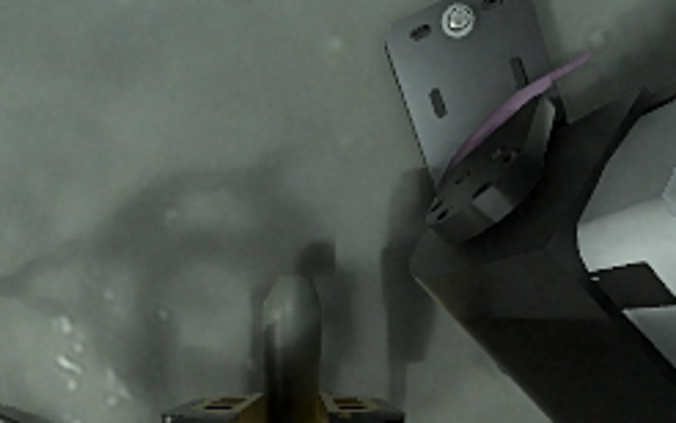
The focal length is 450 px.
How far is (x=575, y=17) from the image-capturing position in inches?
9.10

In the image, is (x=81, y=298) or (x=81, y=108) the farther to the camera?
(x=81, y=298)

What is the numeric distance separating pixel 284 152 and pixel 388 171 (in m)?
0.059

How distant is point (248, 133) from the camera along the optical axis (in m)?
0.250

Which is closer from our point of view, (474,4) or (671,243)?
(671,243)

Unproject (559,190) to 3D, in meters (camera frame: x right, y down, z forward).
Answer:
(0.049, -0.004, 0.105)

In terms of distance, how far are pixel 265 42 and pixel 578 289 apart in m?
0.203

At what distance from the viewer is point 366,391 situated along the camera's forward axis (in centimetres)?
27.2

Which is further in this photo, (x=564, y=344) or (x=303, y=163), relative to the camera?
(x=303, y=163)

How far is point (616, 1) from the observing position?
0.229 m

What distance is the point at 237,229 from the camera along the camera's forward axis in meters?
0.260

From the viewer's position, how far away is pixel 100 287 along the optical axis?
0.271 meters

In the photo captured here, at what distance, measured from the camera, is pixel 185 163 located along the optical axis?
0.836 feet

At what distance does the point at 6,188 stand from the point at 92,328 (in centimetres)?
10.1

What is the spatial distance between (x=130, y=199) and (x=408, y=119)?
0.167 meters

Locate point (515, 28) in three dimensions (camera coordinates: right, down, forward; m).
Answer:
(0.082, -0.087, 0.223)

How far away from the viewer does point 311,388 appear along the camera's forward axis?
0.625 ft

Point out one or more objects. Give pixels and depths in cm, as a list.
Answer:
- screwdriver [287, 322]: 18.0 cm
